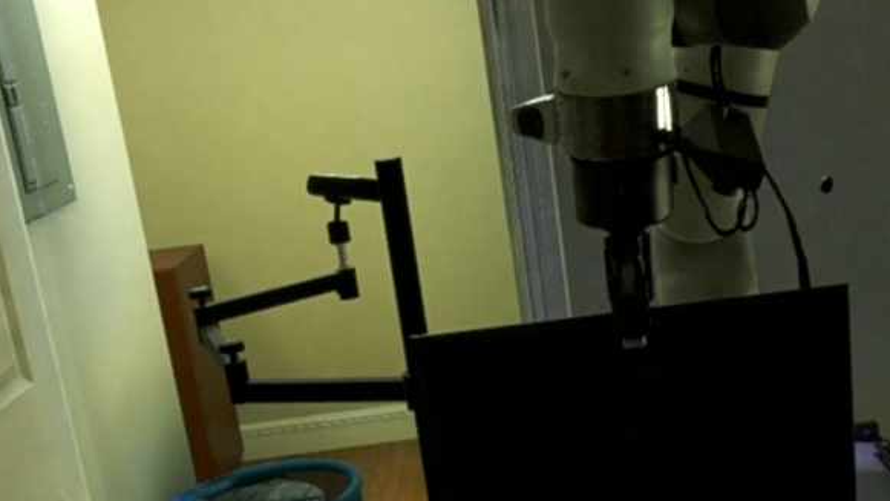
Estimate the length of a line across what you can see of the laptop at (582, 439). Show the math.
True span ≈ 33.8 cm
Opposite edges: (433, 457), (853, 407)
Span in the image = √((853 - 433)² + (457 - 407)²) = 423 px
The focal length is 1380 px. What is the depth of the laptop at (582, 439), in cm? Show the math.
Distance from the camera = focal length × true span / span in the image = 1380 × 33.8 / 423 = 110.3 cm
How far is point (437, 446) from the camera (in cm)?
111.2
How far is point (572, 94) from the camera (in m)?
0.95
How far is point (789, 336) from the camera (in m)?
1.07
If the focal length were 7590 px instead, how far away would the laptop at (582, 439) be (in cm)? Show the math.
Distance from the camera = focal length × true span / span in the image = 7590 × 33.8 / 423 = 606.5 cm
